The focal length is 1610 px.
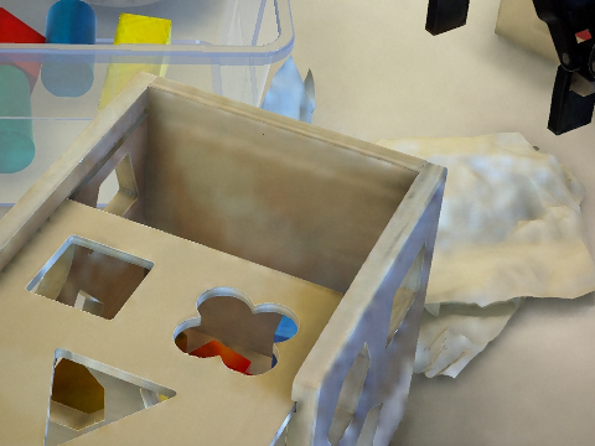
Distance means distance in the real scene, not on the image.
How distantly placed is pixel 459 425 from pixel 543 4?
0.19 m

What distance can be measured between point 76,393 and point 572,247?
0.30 metres

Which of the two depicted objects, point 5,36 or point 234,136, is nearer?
point 234,136

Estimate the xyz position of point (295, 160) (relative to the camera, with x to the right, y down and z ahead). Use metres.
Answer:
(-0.001, -0.026, 0.664)

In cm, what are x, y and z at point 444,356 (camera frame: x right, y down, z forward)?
(6.9, 6.3, 75.7)

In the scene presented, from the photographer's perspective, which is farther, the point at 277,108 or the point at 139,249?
the point at 277,108

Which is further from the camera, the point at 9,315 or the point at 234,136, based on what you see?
the point at 234,136

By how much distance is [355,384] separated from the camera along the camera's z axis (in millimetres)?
619

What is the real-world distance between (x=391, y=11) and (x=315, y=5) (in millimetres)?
47

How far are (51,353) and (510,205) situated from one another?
1.135 ft

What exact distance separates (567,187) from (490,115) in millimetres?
83

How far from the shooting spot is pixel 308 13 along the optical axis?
991 millimetres

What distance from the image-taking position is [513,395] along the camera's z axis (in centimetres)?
75.1

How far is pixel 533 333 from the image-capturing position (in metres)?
0.79

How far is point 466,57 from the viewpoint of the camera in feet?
3.17

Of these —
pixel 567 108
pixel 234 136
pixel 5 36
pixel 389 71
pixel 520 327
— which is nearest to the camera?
pixel 234 136

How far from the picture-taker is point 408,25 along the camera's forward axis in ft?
3.25

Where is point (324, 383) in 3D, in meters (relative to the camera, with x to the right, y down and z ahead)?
(0.009, 0.055, 0.550)

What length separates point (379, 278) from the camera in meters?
0.59

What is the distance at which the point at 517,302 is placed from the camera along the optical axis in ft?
2.60

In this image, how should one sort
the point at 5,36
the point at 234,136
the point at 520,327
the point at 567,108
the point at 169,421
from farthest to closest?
the point at 5,36, the point at 520,327, the point at 567,108, the point at 234,136, the point at 169,421

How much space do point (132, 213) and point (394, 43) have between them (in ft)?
1.05

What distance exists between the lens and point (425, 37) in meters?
0.98
